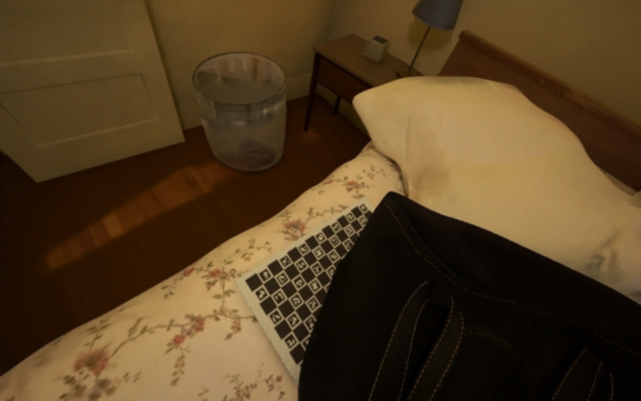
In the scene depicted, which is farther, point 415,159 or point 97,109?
point 97,109

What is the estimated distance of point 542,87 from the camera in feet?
3.250

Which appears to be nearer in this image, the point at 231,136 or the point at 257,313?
the point at 257,313

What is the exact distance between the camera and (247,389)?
0.352 m

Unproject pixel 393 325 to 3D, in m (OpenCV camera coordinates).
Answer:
(0.084, 0.143, 0.295)

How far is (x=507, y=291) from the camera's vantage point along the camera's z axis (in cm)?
34.7

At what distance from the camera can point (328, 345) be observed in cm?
30.1

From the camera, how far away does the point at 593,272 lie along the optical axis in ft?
1.227

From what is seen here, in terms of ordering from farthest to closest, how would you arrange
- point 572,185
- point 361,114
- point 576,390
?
point 361,114, point 572,185, point 576,390

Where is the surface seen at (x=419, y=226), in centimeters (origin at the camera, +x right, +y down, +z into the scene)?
(12.3, 3.3, 31.9)

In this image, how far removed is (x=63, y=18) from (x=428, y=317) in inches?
57.54

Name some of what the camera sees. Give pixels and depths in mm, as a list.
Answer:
- round open-topped bin [233,119]: 1156 mm
- bedside lamp [436,17]: 1131 mm

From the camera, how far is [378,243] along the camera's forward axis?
0.943ft

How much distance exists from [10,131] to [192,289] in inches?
51.98

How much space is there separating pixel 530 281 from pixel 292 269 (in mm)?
333

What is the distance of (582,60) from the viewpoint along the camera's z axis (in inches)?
39.68

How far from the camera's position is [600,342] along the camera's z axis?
1.044 feet

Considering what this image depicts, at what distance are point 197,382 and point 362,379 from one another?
223 mm
